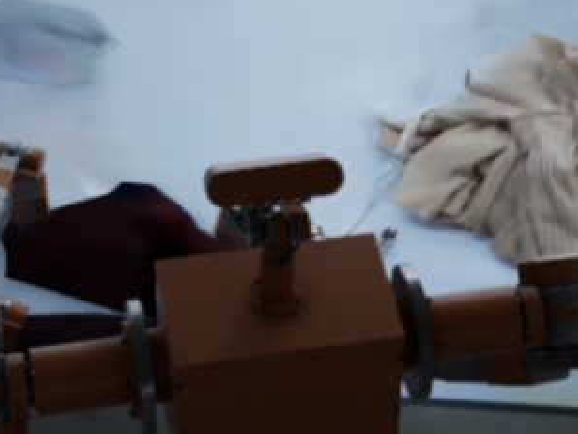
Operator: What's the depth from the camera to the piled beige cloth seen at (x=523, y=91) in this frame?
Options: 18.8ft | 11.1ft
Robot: 11.1ft
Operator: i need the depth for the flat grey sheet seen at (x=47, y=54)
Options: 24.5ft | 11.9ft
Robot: 11.9ft
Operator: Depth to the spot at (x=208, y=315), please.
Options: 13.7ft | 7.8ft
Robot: 7.8ft
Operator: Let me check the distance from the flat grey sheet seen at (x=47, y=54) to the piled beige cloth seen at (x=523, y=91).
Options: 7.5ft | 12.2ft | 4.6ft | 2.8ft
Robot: 2.8ft
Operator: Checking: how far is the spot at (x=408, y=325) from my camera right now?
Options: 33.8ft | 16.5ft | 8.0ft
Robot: 8.0ft
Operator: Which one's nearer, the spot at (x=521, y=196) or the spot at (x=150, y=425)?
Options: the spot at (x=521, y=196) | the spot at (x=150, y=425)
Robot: the spot at (x=150, y=425)
